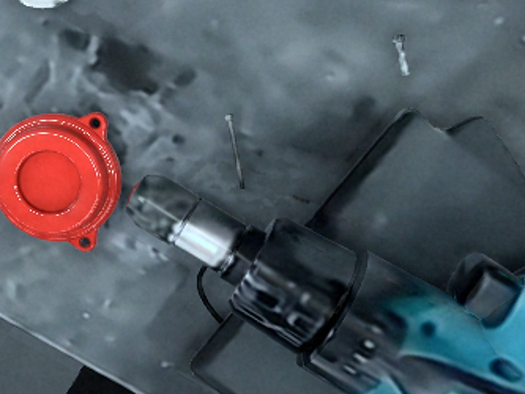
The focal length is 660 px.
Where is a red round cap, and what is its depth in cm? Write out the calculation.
Pixel: (71, 178)
Opposite edges: (14, 124), (108, 218)
Size in the image = sqrt((108 - 14)^2 + (218 - 124)^2) = 133 px
Real size ≈ 6.1 cm
Depth = focal length * real size / size in the image = 660 * 6.1 / 133 = 30.3 cm
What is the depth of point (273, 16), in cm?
30.8
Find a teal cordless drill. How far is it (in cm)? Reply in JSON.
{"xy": [437, 386], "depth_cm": 27.3}
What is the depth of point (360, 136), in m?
0.321
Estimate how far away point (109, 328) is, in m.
0.338
